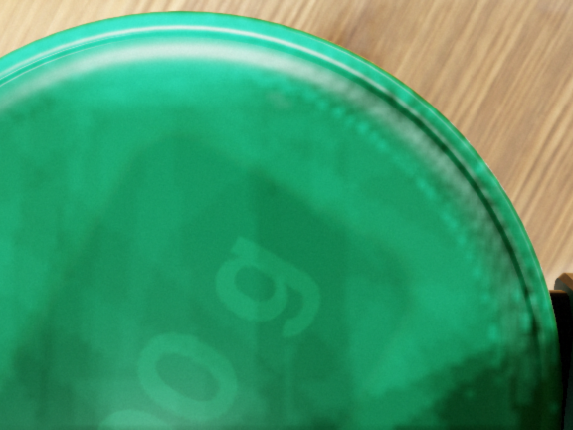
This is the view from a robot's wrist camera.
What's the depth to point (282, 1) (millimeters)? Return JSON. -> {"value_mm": 180}
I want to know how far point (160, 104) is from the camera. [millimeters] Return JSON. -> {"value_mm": 74}
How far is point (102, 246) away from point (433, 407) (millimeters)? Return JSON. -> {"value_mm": 32}
